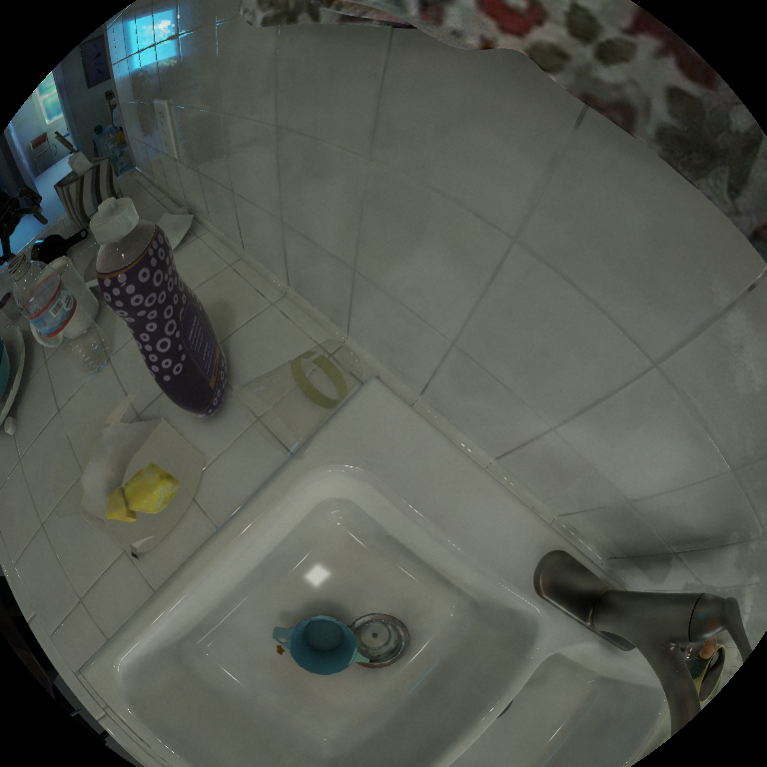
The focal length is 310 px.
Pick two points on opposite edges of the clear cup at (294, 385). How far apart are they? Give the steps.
True size: about 12.1 cm
Endpoints: (259, 434), (328, 339)
Apparent size = sqrt((328 - 259)^2 + (434 - 339)^2) = 117 px
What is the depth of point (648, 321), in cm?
12.4
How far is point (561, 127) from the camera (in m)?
0.092
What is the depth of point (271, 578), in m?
0.399
